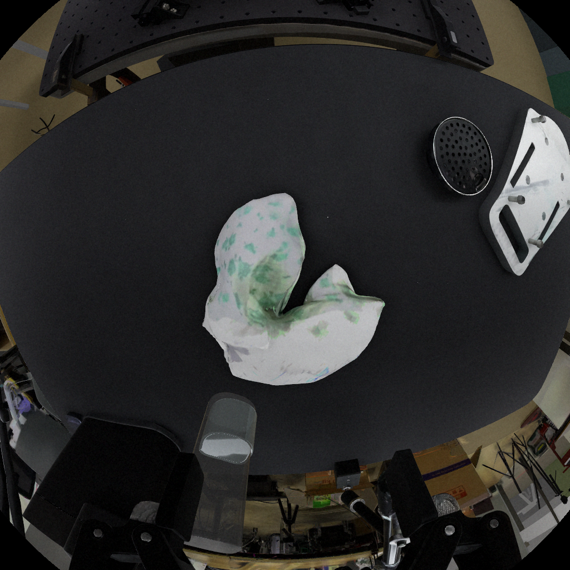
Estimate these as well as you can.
Q1. So which is further, the white board seen at column 540, row 175 or the spot at column 373, row 24?
A1. the white board seen at column 540, row 175

Q2. how far apart the black round perforated dish seen at column 470, row 171 and the white board seen at column 540, row 175
A2. approximately 17.2 cm

Q3. From where this photo was taken, how far away is the spot at column 440, row 85?
A3. approximately 19.4 cm

Q4. Depth reading at the black round perforated dish seen at column 470, row 171?
A4. approximately 20.0 cm

